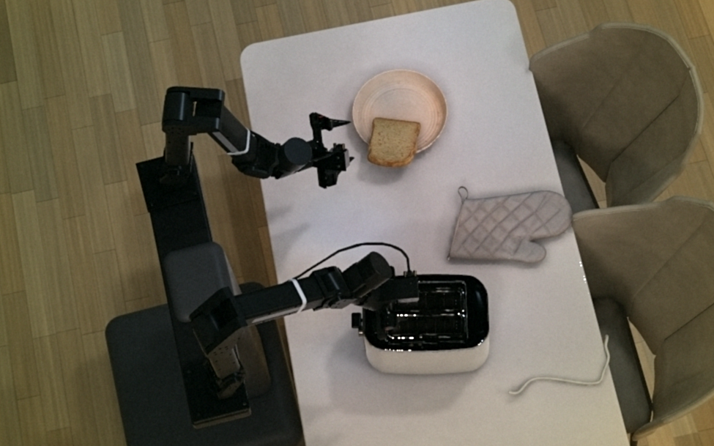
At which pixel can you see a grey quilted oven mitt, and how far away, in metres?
(496,227), 3.226 metres

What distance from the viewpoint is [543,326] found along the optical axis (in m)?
3.166

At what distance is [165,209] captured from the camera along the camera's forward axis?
310.8 centimetres

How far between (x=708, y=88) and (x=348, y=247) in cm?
194.2

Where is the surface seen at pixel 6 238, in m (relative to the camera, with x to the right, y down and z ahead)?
(-1.041, 0.046, 4.132)

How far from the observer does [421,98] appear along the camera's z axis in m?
3.382

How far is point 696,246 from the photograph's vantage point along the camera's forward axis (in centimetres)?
315.5

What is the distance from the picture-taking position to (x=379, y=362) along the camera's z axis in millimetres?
3082

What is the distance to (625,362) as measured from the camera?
3.463 meters

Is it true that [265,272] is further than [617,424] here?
Yes

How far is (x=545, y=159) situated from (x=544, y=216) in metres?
0.163

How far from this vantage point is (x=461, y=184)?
10.849ft

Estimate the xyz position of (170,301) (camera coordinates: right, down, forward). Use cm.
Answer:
(-40.4, 17.0, 302.7)

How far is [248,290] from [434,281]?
2.799ft

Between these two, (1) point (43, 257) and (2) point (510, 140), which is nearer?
(2) point (510, 140)

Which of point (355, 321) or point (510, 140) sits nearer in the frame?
point (355, 321)

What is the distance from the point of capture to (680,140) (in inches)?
126.81

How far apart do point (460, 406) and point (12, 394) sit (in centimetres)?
147.6
